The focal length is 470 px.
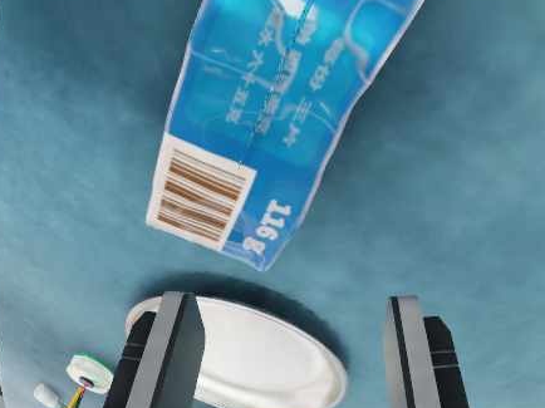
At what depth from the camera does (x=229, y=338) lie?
269 millimetres

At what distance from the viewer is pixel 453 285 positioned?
20.1cm

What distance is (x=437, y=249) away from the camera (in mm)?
189

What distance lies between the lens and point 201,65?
0.107m

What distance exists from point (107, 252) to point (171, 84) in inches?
4.72

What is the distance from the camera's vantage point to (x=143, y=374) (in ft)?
0.306

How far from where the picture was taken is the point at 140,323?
4.32 inches

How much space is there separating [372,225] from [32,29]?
16.4 cm

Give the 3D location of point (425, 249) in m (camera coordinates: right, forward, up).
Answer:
(0.064, 0.190, -0.020)

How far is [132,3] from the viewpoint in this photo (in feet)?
0.493

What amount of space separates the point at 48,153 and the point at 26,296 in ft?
0.533

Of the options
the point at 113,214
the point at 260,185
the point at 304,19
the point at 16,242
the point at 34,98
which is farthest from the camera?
the point at 16,242

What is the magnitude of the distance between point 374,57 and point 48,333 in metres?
0.357

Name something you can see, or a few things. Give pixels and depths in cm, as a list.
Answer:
- blue cookie box (270,108): 11.2 cm
- feather toy (89,374): 33.8 cm

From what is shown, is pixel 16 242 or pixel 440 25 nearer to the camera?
pixel 440 25

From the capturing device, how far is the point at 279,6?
0.094m

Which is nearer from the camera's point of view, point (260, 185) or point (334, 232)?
point (260, 185)

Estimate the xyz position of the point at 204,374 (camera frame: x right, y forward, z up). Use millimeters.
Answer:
(-49, 307, -118)
